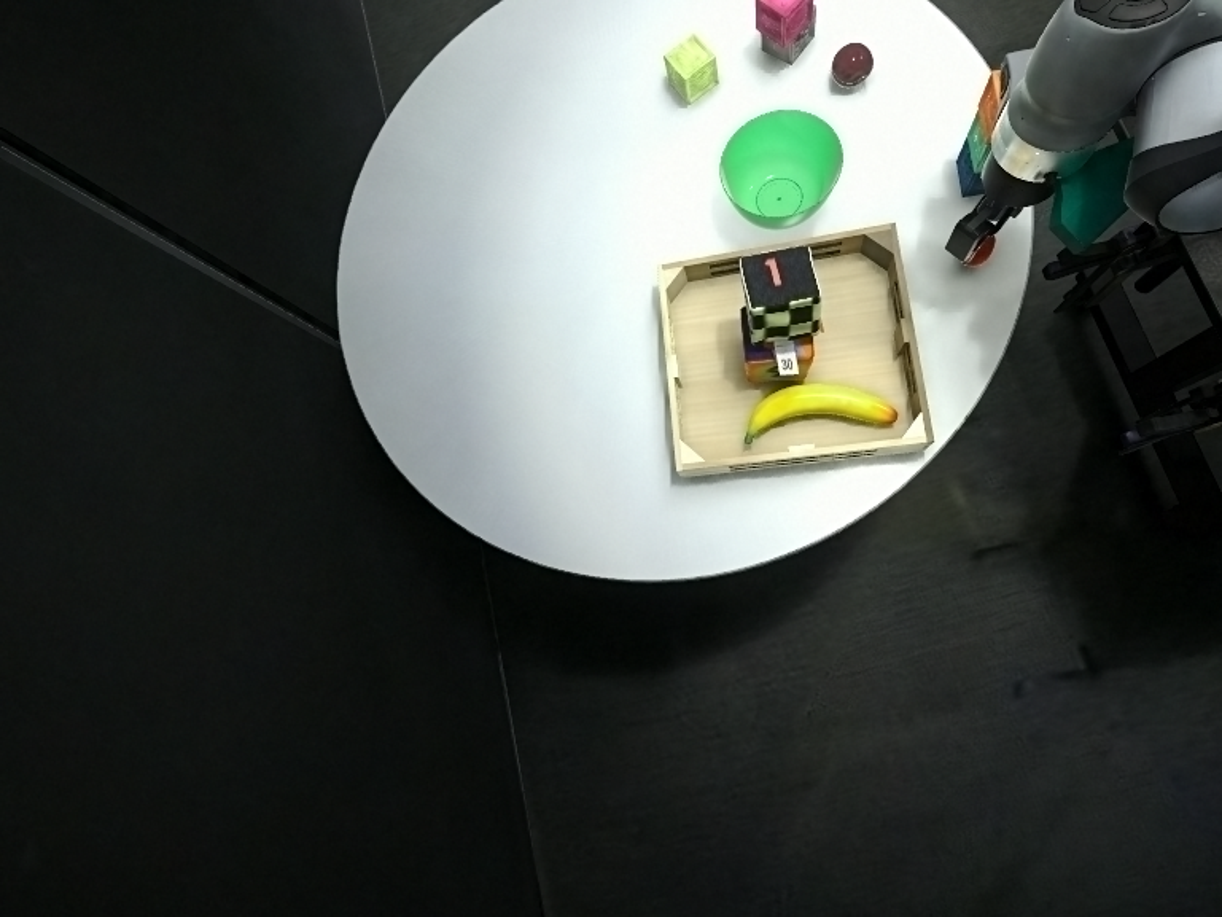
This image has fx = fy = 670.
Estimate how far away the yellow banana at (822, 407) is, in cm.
79.8
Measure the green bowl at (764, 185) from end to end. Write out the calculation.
Physical size: about 15.5 cm
Edges: (736, 211), (825, 122)
Apparent size = sqrt((825 - 736)^2 + (211 - 122)^2) = 126 px
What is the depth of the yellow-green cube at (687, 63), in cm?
91.4
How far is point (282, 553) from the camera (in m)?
0.990
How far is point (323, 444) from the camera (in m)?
1.163
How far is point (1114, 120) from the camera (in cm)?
57.3
